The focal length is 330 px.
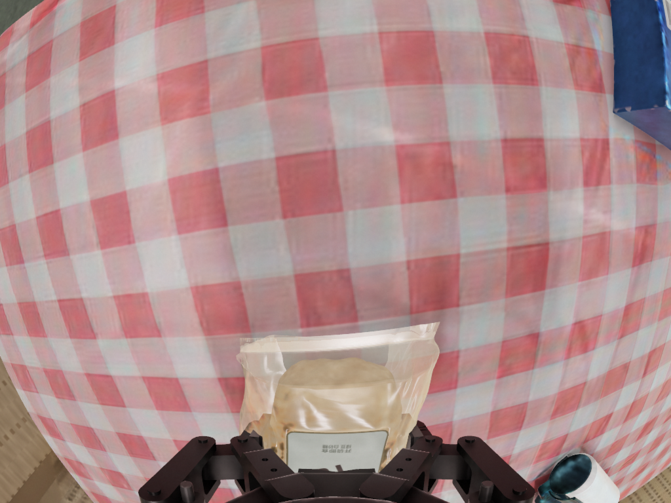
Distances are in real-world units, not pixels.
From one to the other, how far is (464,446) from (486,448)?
11 millimetres

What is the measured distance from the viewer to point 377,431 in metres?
0.13

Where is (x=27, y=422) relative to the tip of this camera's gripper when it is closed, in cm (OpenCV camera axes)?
(-49.5, 16.9, 12.6)

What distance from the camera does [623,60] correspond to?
0.13 m

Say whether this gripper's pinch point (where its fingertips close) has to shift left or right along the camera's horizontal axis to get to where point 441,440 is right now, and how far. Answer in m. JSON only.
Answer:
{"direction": "right", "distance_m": 0.049}

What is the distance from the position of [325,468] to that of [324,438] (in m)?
0.02

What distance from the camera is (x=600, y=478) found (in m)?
0.18

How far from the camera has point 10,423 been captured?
27.3 cm

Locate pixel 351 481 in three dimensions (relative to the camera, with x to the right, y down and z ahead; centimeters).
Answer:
(0.6, 8.6, 10.1)

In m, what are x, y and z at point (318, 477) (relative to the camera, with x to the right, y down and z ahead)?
(-0.006, 0.086, 0.104)

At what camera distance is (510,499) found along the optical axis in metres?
0.07

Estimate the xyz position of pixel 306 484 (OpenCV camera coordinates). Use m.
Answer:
(-0.009, 0.076, 0.087)

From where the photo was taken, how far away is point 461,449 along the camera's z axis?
120 millimetres

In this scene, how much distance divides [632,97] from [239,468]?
30.3 cm

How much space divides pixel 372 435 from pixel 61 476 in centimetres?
54.8

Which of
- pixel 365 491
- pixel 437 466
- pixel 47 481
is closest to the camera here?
pixel 365 491

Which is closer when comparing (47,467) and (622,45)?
(622,45)

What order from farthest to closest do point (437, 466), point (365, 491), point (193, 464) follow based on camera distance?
1. point (437, 466)
2. point (193, 464)
3. point (365, 491)

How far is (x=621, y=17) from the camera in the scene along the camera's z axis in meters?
0.12

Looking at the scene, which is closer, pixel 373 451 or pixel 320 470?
pixel 320 470

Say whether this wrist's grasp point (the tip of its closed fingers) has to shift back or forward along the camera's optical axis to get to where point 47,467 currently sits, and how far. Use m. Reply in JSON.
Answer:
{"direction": "forward", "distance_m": 0.106}

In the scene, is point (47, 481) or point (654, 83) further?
point (47, 481)

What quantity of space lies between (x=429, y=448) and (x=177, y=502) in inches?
4.17

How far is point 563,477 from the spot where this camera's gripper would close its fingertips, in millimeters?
243

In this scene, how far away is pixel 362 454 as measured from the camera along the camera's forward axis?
13.4cm

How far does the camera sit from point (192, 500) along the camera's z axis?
86 mm

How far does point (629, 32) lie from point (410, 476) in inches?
11.05
